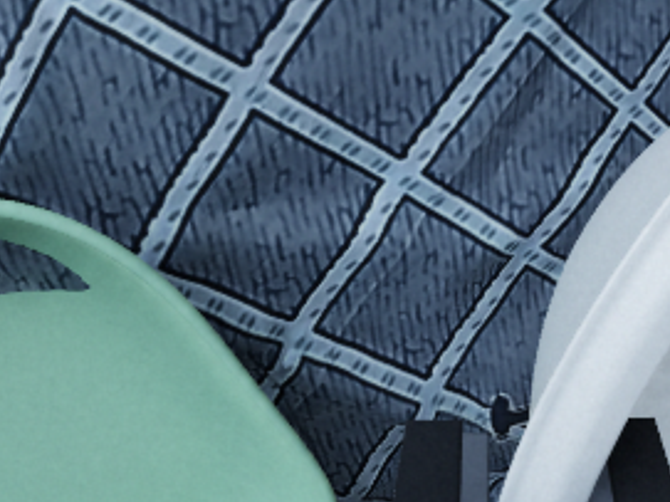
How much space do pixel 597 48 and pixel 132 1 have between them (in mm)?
101

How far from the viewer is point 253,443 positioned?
0.567 ft

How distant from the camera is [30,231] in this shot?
134 millimetres

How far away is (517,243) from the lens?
0.176 metres

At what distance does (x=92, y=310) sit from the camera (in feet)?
0.494

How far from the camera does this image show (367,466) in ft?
0.647

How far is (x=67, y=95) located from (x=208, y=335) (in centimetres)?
5.1

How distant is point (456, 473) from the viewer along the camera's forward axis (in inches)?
3.06

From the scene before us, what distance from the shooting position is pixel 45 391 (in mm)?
156

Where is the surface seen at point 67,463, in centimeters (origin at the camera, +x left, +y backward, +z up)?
(6.5, -16.7, -4.9)

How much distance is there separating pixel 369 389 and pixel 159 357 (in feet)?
0.170

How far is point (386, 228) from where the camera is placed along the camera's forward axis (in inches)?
6.50

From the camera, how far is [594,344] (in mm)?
65

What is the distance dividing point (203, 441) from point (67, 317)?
46mm

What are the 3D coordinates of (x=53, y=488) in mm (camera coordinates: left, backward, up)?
(70, -169, -56)

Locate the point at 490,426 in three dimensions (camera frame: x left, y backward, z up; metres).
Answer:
(-0.041, -0.196, -0.048)
